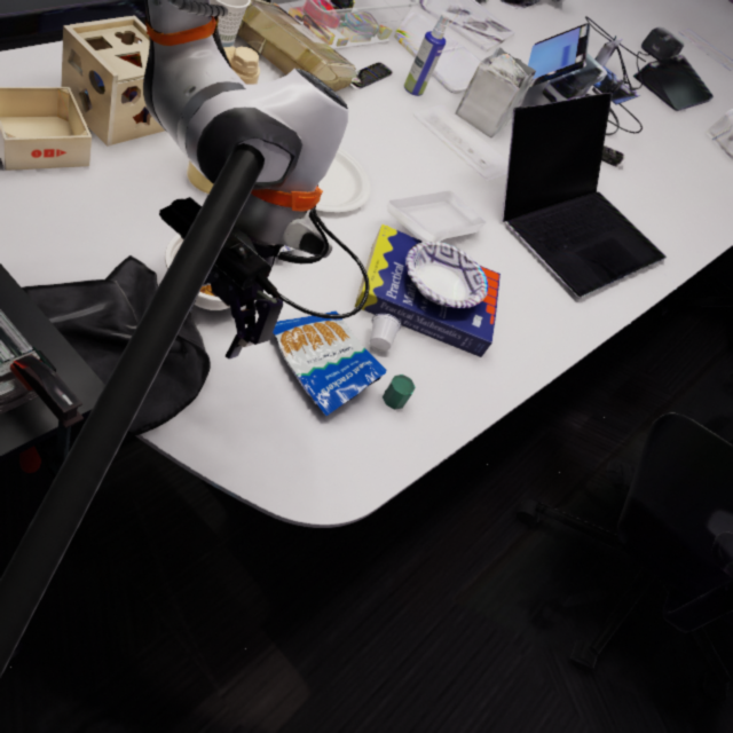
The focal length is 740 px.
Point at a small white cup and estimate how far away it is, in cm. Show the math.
Location: (383, 324)
Opposite edges: (384, 351), (386, 313)
Size in pixels = √((386 − 384)² + (351 − 313)²) = 38 px
Physical size ≈ 6.1 cm
Distance from the camera = focal length × physical size ÷ size in pixels = 740 × 6.1 ÷ 38 = 118.8 cm
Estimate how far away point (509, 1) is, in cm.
228.9
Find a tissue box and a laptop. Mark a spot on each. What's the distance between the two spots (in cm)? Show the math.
Tissue box: pixel (496, 94), depth ≈ 169.0 cm
Laptop: pixel (569, 129), depth ≈ 159.3 cm
Difference across the image ≈ 18.0 cm
Depth difference = 169.0 − 159.3 = 9.7 cm
Straight-line distance = √(difference across the image² + depth difference²) = √(18.0² + 9.7²) = 20.4 cm
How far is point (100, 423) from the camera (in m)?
0.320
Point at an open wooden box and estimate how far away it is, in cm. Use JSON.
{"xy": [45, 134], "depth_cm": 124.9}
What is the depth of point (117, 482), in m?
1.713
